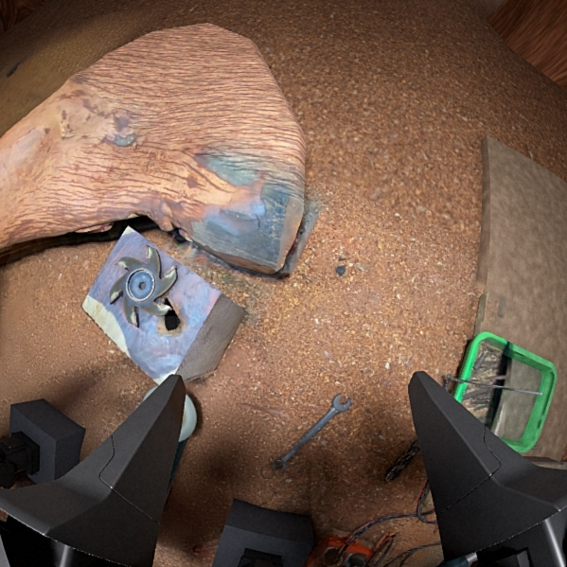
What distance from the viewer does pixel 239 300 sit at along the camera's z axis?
18.54 inches

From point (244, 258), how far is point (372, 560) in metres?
0.64

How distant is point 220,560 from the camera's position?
31.6 centimetres

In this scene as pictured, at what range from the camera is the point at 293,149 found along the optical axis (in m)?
0.35

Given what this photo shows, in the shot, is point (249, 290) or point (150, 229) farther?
point (150, 229)

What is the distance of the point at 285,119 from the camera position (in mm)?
366

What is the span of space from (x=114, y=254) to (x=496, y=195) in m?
0.70

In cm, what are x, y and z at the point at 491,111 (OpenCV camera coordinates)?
(58.8, -48.0, 57.5)

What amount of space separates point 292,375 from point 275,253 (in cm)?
21.6

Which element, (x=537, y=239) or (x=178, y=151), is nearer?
(x=178, y=151)

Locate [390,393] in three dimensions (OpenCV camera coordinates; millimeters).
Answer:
(184, 190, 458)

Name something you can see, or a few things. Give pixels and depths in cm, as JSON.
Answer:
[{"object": "large wooden log", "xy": [204, 90], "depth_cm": 40.5}, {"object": "silver open end wrench", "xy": [341, 408], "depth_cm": 44.8}]

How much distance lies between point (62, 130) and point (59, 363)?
0.46 meters

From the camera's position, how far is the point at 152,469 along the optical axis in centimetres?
7.1

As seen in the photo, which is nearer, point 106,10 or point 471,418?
point 471,418

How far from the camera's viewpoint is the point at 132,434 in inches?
2.70

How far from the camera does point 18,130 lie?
0.998 ft

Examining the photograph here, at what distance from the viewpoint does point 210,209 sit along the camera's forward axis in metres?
0.34
